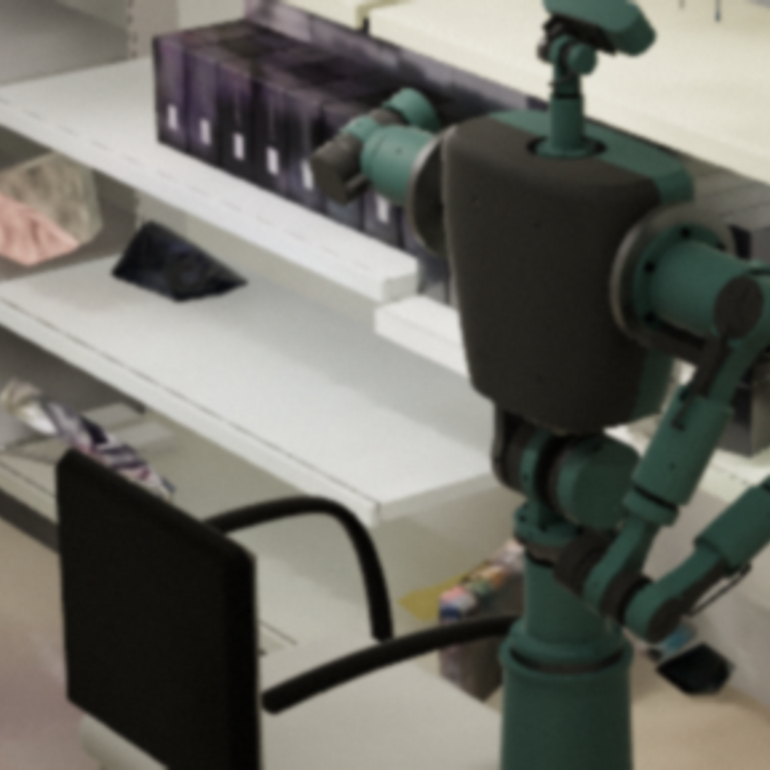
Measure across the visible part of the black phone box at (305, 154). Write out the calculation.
Physical span ≈ 18.4 cm
Opposite edges: (296, 203), (320, 85)
Apparent span = √((320 - 296)² + (203 - 85)²) = 120 px
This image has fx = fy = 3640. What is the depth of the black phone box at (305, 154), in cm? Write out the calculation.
Depth = focal length × physical span / apparent span = 3640 × 18.4 / 120 = 558.1 cm
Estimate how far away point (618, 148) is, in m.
4.07
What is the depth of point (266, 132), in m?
5.54
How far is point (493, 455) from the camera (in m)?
4.24
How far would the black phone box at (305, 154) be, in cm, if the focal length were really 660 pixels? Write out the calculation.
Depth = focal length × physical span / apparent span = 660 × 18.4 / 120 = 101.2 cm
